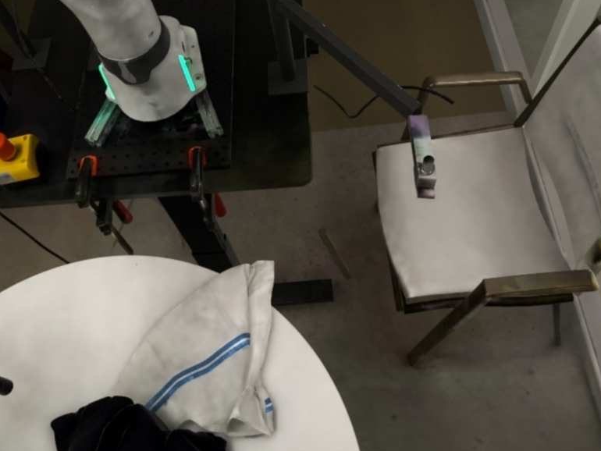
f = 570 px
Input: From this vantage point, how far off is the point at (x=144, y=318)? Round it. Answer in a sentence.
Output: As far as I can tell, the point at (x=144, y=318) is 1.04 m from the camera.
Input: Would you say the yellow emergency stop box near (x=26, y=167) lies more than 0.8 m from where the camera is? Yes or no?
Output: yes
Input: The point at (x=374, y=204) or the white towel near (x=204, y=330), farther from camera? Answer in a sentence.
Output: Of the pair the point at (x=374, y=204) and the white towel near (x=204, y=330), the one farther out is the point at (x=374, y=204).
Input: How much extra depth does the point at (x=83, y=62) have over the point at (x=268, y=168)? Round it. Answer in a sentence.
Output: Subtracting the depth of the point at (x=268, y=168) from that of the point at (x=83, y=62) gives 0.16 m.
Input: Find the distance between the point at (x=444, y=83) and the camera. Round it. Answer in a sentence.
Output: The camera is separated from the point at (x=444, y=83) by 1.36 m.
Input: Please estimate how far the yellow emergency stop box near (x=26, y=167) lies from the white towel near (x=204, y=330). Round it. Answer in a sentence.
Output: The actual distance between the yellow emergency stop box near (x=26, y=167) and the white towel near (x=204, y=330) is close to 0.42 m.
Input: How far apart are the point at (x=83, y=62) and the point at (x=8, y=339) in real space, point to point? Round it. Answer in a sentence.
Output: distance from the point at (x=83, y=62) to the point at (x=8, y=339) is roughly 0.57 m
